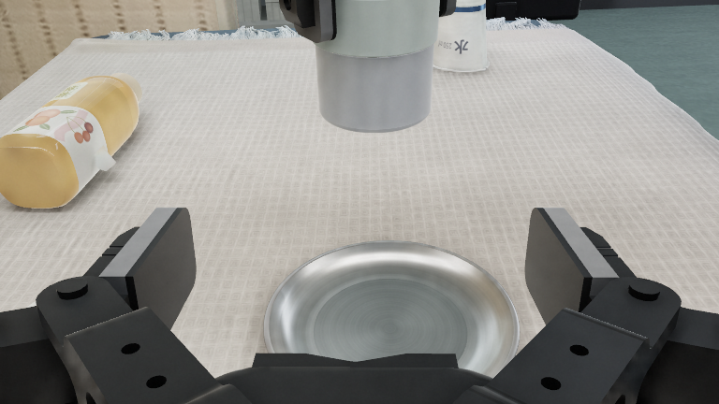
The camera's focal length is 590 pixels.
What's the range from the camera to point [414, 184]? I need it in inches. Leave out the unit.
18.5
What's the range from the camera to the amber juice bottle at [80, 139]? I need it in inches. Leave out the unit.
17.9
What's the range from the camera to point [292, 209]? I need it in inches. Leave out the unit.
17.5
